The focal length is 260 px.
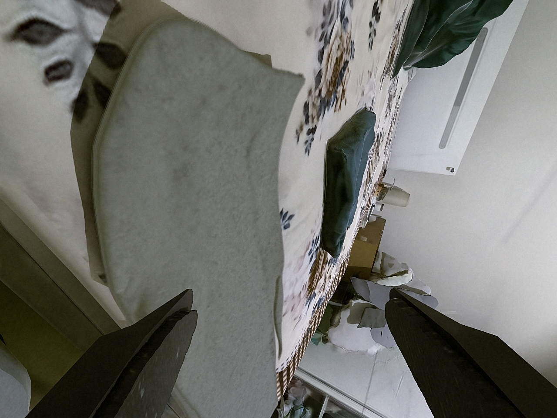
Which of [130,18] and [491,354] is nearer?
[491,354]

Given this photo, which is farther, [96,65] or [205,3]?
[205,3]

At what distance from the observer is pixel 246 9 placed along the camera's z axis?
22.4 cm

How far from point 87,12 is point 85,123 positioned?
0.197ft

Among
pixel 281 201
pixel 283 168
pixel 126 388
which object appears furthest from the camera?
pixel 281 201

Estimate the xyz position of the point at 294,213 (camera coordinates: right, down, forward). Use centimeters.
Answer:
(2.8, 0.7, 44.8)

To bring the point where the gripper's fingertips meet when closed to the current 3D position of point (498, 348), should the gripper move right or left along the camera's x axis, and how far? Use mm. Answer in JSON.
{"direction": "right", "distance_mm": 46}

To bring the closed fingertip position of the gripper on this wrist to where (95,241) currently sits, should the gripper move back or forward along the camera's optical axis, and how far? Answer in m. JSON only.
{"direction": "forward", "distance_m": 0.085}

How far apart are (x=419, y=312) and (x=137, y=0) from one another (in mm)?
224

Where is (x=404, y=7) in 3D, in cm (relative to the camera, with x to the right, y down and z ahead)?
(38.3, -61.5, 78.4)

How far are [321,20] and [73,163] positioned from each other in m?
0.313

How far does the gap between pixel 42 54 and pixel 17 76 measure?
17mm

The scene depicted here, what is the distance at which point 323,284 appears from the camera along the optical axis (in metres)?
0.822

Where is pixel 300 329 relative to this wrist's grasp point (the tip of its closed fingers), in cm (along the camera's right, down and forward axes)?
(5.8, 31.3, 63.2)

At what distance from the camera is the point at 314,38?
316 mm

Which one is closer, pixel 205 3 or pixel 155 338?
pixel 155 338

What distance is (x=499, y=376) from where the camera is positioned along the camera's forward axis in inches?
2.04

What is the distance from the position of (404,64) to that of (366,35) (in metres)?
0.955

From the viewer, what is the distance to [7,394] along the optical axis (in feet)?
1.228

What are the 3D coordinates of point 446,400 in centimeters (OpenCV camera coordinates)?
(3.9, 4.5, 6.1)

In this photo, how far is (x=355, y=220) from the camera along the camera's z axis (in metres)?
1.044

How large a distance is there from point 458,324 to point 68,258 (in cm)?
23.5

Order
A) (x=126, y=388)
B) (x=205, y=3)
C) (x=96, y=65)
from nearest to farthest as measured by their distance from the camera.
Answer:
(x=126, y=388)
(x=96, y=65)
(x=205, y=3)

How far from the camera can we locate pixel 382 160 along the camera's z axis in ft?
5.089

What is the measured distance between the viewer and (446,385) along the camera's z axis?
6.0 centimetres

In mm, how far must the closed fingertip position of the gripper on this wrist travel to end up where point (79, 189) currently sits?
156

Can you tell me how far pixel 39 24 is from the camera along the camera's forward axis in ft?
0.426
